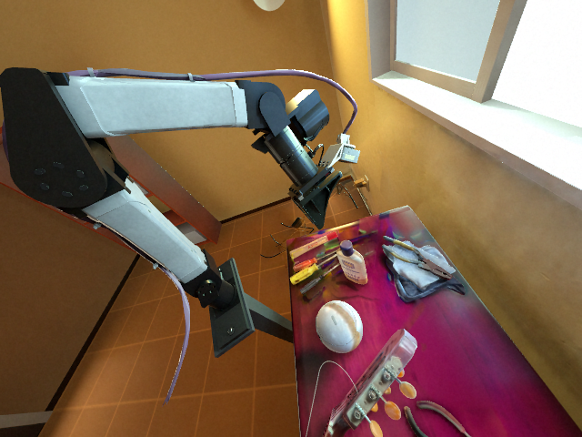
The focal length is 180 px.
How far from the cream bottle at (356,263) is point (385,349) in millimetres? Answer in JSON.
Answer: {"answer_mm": 155}
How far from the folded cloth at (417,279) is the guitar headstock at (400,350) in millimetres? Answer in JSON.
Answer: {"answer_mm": 208}
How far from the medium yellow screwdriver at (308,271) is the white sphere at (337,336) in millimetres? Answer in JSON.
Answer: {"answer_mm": 199}
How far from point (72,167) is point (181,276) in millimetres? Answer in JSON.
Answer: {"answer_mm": 219}
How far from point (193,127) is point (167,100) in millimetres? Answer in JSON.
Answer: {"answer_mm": 37}
